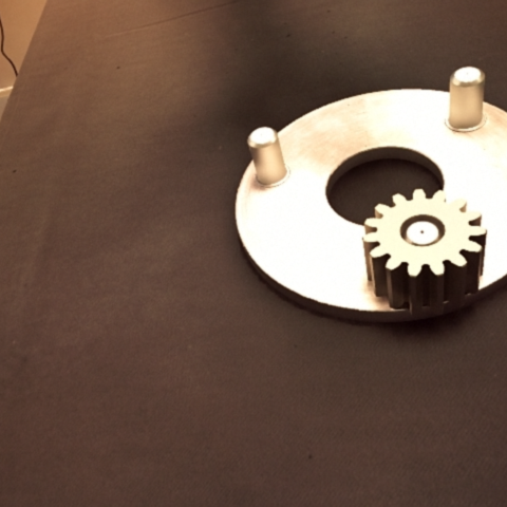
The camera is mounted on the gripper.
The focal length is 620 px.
- breadth of the gear: 4 cm.
- viewer distance to the gear: 23 cm.
